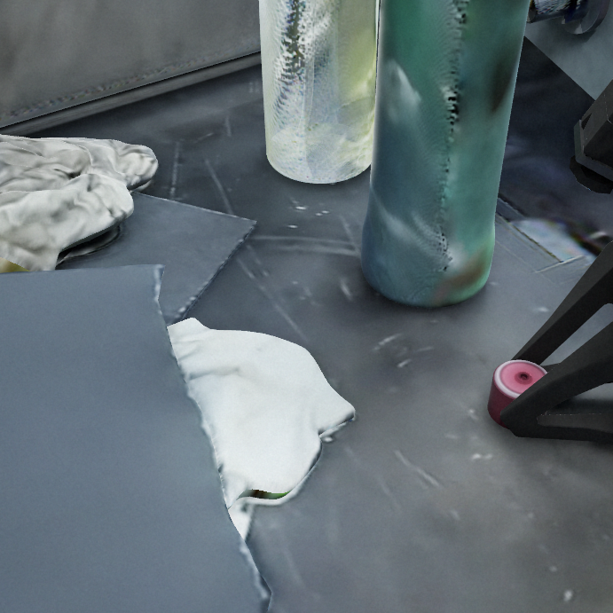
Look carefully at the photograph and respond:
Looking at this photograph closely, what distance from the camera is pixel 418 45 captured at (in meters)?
0.331

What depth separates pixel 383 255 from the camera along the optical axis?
40.3 centimetres

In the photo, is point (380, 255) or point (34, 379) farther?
point (380, 255)

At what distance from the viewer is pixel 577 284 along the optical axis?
13.38 inches

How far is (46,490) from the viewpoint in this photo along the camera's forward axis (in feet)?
0.988

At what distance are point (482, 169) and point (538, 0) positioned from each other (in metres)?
0.111

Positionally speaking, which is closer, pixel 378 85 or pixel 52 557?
pixel 52 557

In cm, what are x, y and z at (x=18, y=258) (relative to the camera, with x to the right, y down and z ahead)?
(-15.1, -2.5, 42.2)

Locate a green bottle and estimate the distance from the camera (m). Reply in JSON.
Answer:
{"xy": [456, 43], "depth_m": 0.325}

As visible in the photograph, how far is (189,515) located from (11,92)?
35.2 cm

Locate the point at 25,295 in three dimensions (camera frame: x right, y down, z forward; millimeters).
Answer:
(-124, -5, 357)

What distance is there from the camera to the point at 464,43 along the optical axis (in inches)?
12.80

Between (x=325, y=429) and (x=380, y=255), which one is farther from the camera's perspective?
(x=380, y=255)

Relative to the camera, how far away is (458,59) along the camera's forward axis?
12.97 inches

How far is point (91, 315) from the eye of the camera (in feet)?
1.174

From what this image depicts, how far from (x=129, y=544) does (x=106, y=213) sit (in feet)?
0.684

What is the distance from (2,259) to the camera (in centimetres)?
42.1

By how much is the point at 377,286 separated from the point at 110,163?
0.621ft
